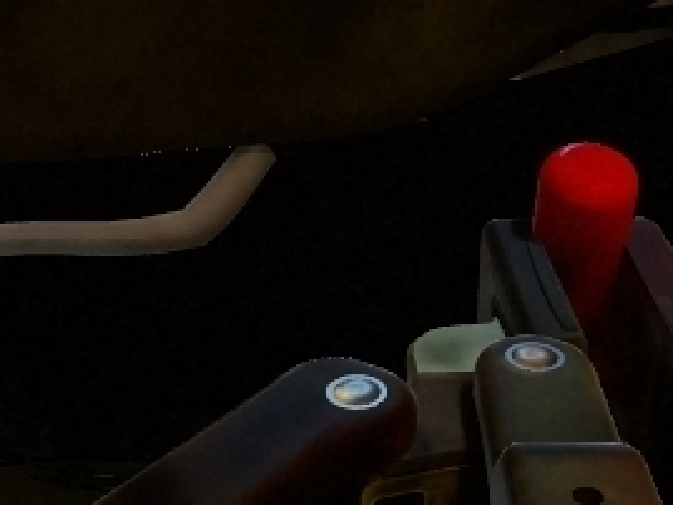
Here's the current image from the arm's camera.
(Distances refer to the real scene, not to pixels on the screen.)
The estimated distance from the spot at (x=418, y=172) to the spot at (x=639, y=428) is 0.366 meters.
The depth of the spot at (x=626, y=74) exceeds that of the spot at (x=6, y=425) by 0.072 meters.
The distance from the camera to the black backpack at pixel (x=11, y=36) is 0.141 meters.
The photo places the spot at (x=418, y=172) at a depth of 0.518 meters.
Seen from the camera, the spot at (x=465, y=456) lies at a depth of 0.125 meters.
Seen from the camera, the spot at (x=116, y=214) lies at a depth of 0.578 meters.
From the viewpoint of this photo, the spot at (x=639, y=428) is 0.155 meters away.
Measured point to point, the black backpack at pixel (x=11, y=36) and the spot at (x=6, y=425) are 0.299 meters apart.
